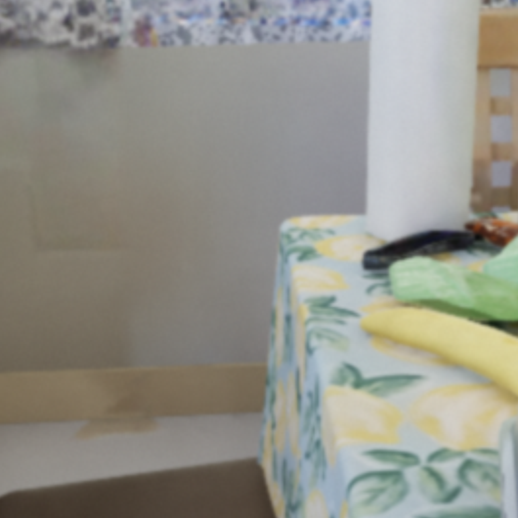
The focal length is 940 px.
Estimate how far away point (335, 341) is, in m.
0.677
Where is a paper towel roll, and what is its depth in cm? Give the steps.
Location: (403, 96)
Edge pixels: (369, 88), (474, 91)
Apparent size = √((474 - 369)² + (91 - 88)²) = 105 px
True size ≈ 9.8 cm
Distance from the camera = focal length × true size / apparent size = 940 × 9.8 / 105 = 87.7 cm
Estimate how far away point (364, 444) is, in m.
0.536
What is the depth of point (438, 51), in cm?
84.5
